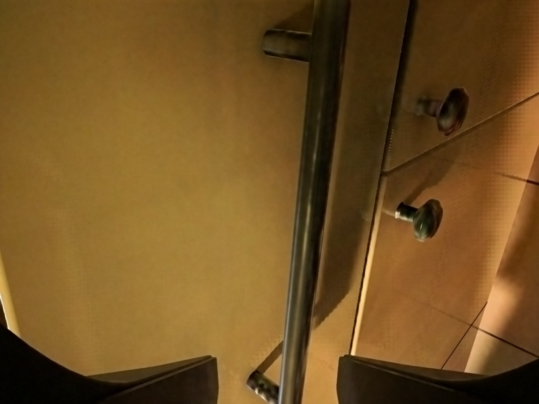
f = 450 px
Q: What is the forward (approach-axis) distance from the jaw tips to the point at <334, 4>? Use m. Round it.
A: About 0.06 m, forward only.
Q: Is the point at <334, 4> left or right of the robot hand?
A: Right!
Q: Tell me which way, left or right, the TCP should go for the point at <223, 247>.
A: Hmm, left.
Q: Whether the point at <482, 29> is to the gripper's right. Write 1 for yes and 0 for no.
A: 1
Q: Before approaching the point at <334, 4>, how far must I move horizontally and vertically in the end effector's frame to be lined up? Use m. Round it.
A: Go 0.02 m right and 0.08 m up.
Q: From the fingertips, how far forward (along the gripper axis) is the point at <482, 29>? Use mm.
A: About 269 mm along the axis.
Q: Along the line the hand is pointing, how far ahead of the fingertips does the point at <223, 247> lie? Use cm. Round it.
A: Looks like 7 cm.
